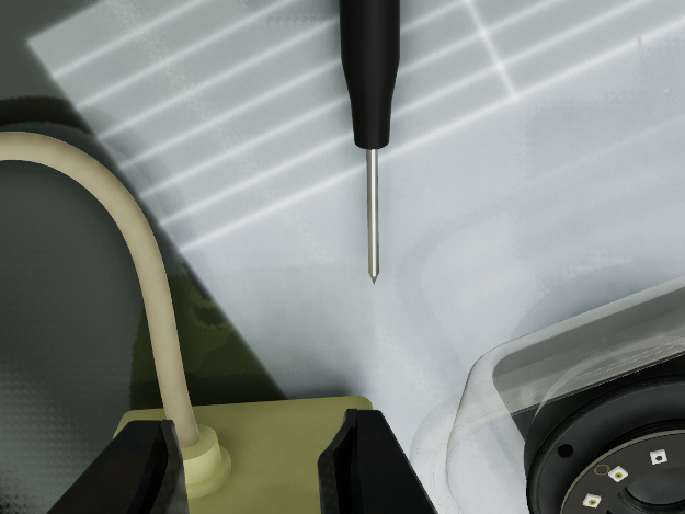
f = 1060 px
what is distance of the point at (258, 174) to the camera
Use inches. A rough figure will do.
Answer:
10
does the point at (494, 31) exceed 17 inches in distance from the camera
Answer yes or no.
Answer:
No.
What distance is the point at (303, 233) from the camera at? Use inches. A rough figure will do.
Answer:
10
what depth is the point at (423, 82) at
Use inches. A rough figure will do.
Answer:
9
Please give distance of the point at (303, 233) from the point at (423, 82). Use inches. A rough figure will do.
Answer:
2
